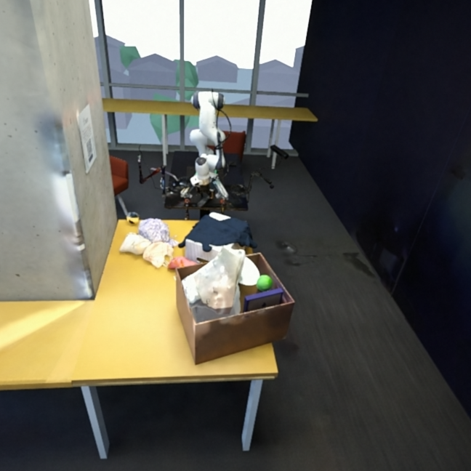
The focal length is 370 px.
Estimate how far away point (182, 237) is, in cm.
251.6
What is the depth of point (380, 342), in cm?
283.3
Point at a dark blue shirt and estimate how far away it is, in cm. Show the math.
Location: (206, 226)
Edges: (188, 233), (251, 233)
Size in the image = 251 − 188 = 63 px
True size ≈ 41.3 cm
Distance = focal length × true size ÷ size in the image = 370 × 41.3 ÷ 63 = 242.6 cm
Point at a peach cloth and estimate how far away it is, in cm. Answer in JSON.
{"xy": [153, 256], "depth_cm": 229.5}
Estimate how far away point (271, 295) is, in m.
1.76
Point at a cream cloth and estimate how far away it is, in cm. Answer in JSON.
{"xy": [129, 243], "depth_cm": 230.4}
